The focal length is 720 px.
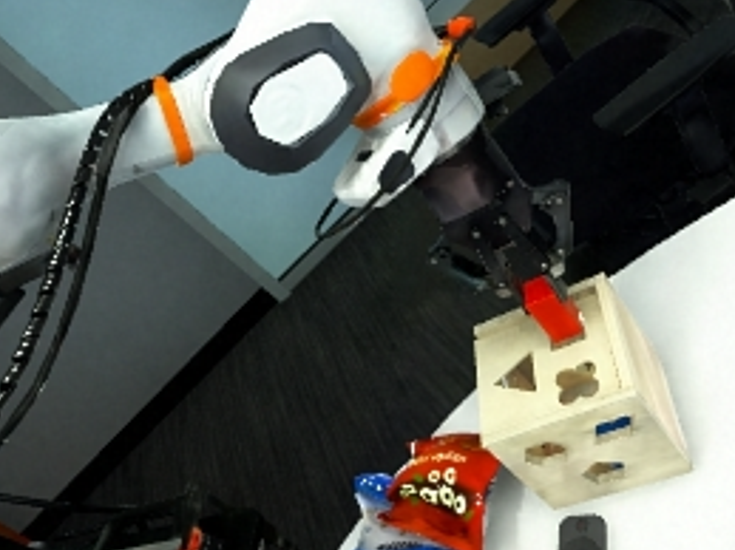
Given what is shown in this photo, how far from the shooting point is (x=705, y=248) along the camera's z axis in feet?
2.595

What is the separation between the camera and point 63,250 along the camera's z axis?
496mm

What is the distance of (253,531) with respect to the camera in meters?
0.955

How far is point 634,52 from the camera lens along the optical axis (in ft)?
4.888

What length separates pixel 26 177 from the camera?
493 mm

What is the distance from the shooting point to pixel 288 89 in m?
0.480

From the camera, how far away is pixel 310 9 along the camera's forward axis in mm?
486

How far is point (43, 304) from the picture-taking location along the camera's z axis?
487 millimetres

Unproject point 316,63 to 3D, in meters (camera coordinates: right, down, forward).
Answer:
(-0.033, -0.139, 0.481)

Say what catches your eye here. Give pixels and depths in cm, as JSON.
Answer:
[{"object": "wooden toy box", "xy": [620, 361], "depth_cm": 59.7}]

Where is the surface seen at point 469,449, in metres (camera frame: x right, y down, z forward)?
(0.105, 0.177, 0.730)
